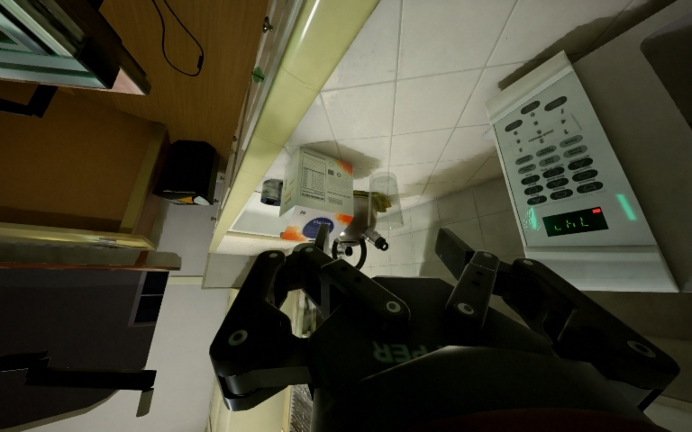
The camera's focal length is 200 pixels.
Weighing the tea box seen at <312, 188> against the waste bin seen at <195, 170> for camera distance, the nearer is the tea box.
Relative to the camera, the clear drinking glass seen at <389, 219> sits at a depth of 449 millimeters.
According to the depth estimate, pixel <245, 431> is 1169 millimeters from the camera.
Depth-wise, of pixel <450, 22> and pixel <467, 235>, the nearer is pixel <450, 22>.
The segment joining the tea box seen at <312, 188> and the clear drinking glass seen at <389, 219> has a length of 184 millimeters.
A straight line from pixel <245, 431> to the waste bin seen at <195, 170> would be 1803 millimeters long.
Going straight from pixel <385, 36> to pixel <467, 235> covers 525 millimeters.
